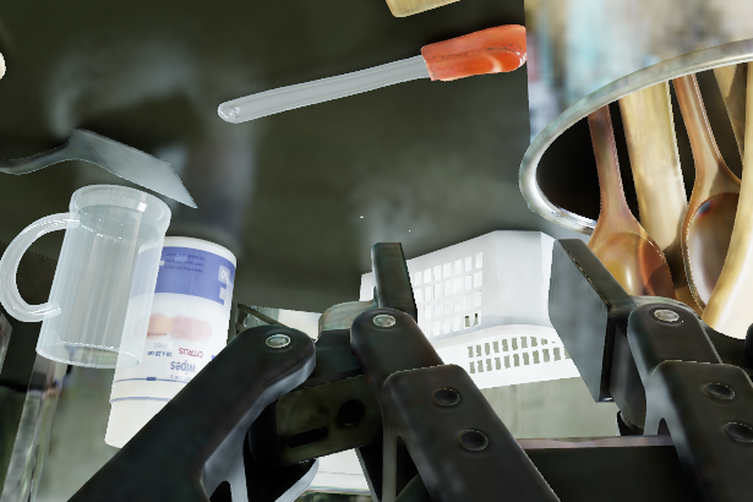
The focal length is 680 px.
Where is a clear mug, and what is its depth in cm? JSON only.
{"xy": [94, 309], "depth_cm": 58.2}
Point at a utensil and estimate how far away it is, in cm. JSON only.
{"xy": [445, 58], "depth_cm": 43.2}
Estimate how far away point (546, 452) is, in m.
0.091
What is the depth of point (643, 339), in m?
0.114
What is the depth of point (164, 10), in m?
0.418
